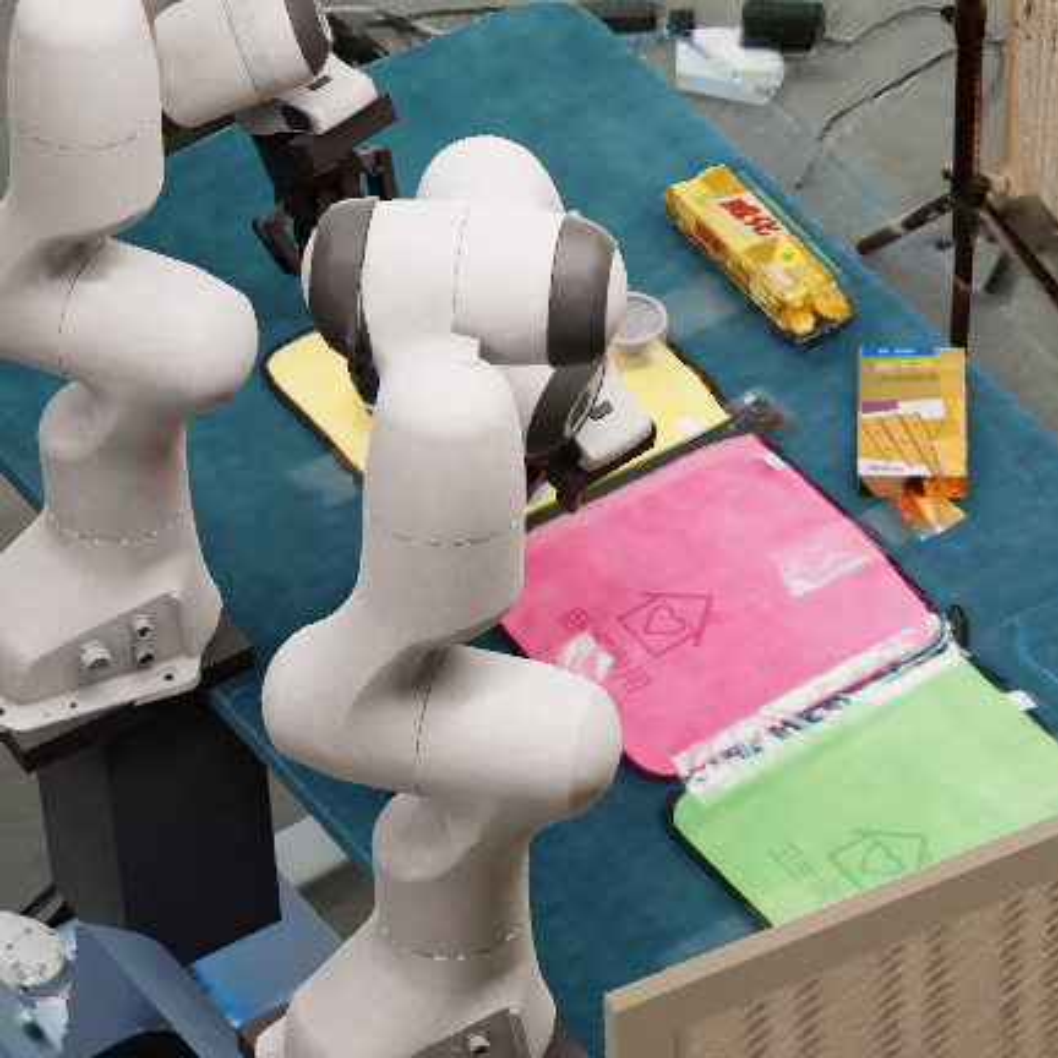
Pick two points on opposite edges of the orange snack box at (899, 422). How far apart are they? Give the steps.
Actual size ≈ 8.8 cm
Edges: (857, 422), (964, 422)
Size in the image = 964 - 857 = 107 px
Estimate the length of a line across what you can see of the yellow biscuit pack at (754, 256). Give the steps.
Actual size ≈ 6.3 cm
Edges: (732, 279), (785, 227)
Size in the image = √((785 - 732)² + (279 - 227)²) = 74 px
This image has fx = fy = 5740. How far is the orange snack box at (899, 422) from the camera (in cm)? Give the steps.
Depth = focal length · actual size / size in the image = 5740 · 8.8 / 107 = 472.1 cm
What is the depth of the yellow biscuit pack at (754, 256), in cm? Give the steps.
Depth = focal length · actual size / size in the image = 5740 · 6.3 / 74 = 488.7 cm
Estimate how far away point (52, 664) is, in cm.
444.4
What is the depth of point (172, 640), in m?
4.49
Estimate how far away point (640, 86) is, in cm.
503.1
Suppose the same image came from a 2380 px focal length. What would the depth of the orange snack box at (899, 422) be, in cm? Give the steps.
Depth = focal length · actual size / size in the image = 2380 · 8.8 / 107 = 195.7 cm
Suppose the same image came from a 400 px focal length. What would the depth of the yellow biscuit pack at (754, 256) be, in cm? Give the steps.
Depth = focal length · actual size / size in the image = 400 · 6.3 / 74 = 34.1 cm
